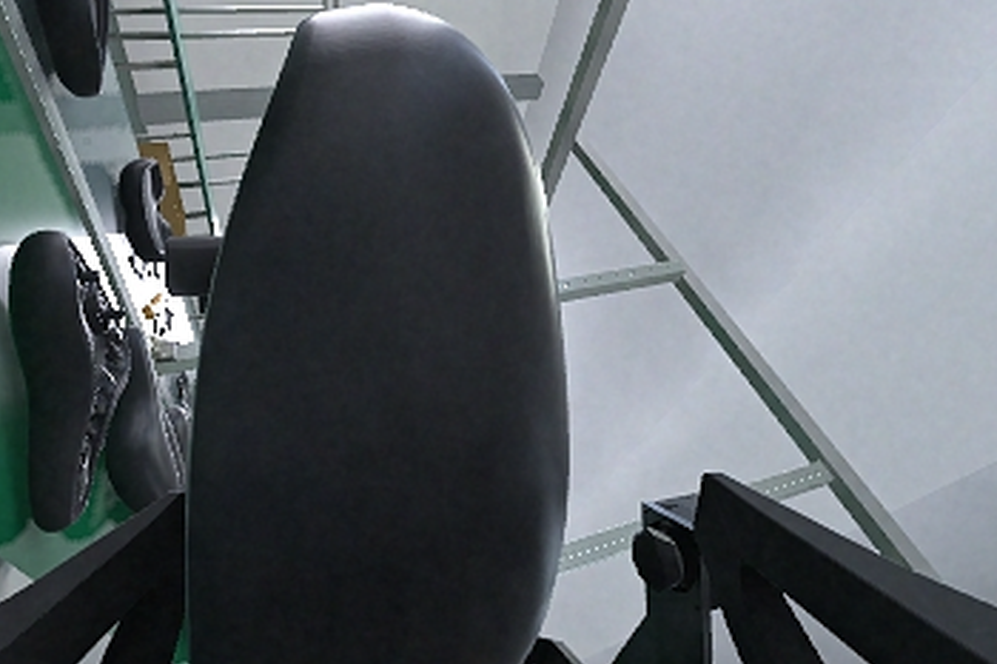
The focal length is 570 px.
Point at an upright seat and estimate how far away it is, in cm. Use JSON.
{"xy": [388, 391], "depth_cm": 6.3}
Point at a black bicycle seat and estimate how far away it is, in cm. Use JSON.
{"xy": [78, 414], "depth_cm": 49.1}
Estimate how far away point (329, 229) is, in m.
0.067
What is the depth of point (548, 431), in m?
0.074
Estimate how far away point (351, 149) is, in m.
0.072
